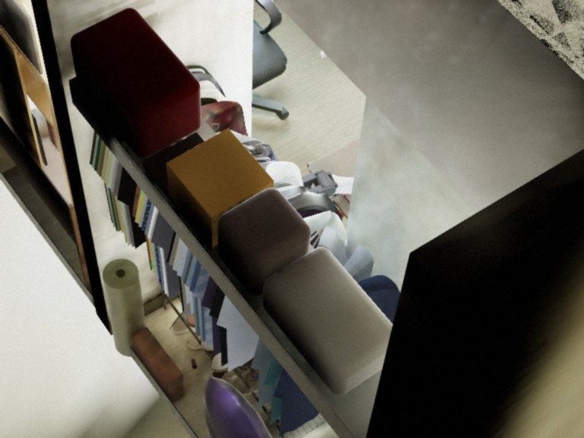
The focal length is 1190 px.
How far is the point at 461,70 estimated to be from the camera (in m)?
2.886

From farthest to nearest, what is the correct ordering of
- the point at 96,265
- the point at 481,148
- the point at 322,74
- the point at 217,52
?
the point at 322,74 → the point at 96,265 → the point at 217,52 → the point at 481,148

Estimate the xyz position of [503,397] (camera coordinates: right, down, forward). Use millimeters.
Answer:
(546, 461, 3067)

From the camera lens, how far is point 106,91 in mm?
3471

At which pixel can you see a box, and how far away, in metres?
[157, 360], 4.920 metres

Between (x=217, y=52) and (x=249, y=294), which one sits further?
(x=217, y=52)

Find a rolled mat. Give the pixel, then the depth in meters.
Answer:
(119, 298), 4.710 meters

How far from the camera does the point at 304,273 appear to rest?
10.552 feet

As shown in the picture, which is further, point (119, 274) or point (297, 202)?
point (119, 274)

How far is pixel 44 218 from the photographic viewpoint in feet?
18.108

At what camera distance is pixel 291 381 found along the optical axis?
11.844 feet

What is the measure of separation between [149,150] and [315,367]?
2.799 ft

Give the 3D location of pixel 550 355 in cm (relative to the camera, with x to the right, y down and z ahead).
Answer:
(66.4, 35.0, 304.0)

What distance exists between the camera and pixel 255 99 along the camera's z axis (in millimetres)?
5818

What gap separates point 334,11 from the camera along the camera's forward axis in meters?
3.273

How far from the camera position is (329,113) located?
19.415 ft

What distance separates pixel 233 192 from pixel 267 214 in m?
0.130

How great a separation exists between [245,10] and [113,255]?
122.5cm

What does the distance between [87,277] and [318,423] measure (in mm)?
1186
